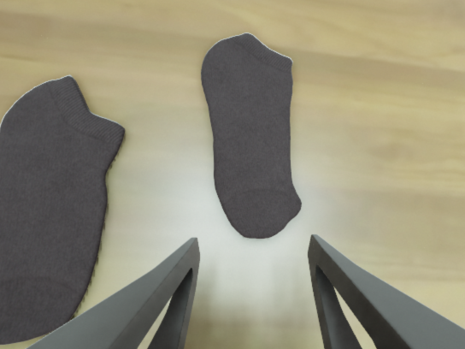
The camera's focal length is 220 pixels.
### For the dark sock at (x=50, y=227), what's the left/right correction for the gripper? A rough figure will do. Don't use digits.
left: six inches

### How far in front of the tool tip does the dark sock at (x=50, y=227) sit along the gripper's pointing direction, ignoring sideways offset? A rough figure will do. Don't use digits.
two inches

### How far in the gripper's pointing direction does the point at (x=330, y=72) lie beyond the fingertips? A rough figure will do. Don't use digits.
seven inches

### Please estimate how far the point at (x=104, y=268) lies ahead of the gripper tips along its pointing axis. A rough figure will do. Don't use digits.
one inch

